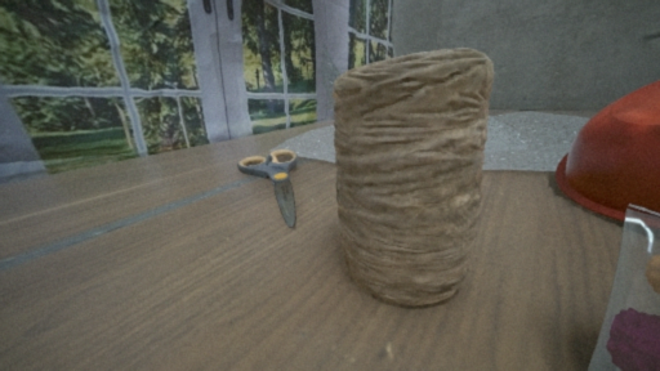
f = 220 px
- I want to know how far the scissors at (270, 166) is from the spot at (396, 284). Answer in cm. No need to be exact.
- About 22 centimetres.
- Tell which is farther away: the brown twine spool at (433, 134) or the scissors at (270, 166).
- The scissors.
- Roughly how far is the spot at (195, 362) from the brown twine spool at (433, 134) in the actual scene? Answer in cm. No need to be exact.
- About 13 centimetres.
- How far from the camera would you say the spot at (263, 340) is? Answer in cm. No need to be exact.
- About 10 centimetres.
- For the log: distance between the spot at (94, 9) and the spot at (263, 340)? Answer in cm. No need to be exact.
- About 49 centimetres.
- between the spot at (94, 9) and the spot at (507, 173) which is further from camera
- The spot at (94, 9).
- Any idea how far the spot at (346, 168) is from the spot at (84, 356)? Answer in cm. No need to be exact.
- About 14 centimetres.
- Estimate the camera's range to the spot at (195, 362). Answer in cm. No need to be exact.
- About 9 centimetres.
